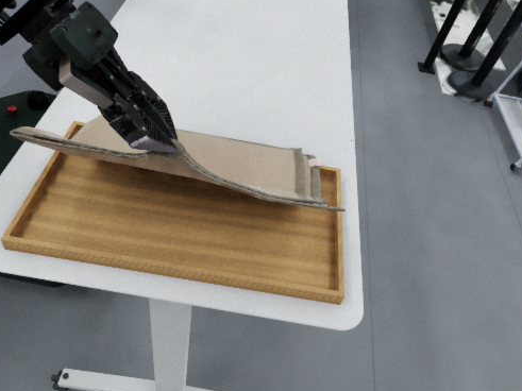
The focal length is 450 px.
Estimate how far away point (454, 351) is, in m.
1.499
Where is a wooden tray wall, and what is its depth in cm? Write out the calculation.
Pixel: (162, 266)
Edges: (0, 240), (344, 297)
Size in pixels = sqrt((344 - 0)^2 + (297 - 240)^2) = 349 px
Physical size: about 49.1 cm
Depth = focal length * physical size / size in pixels = 450 * 49.1 / 349 = 63.3 cm
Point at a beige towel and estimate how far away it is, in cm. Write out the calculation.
Pixel: (295, 179)
Edges: (15, 128), (320, 180)
Size in pixels = sqrt((320 - 15)^2 + (180 - 128)^2) = 309 px
Physical size: about 45.6 cm
Depth = focal length * physical size / size in pixels = 450 * 45.6 / 309 = 66.4 cm
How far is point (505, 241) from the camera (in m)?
1.879
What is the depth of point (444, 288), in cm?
166.6
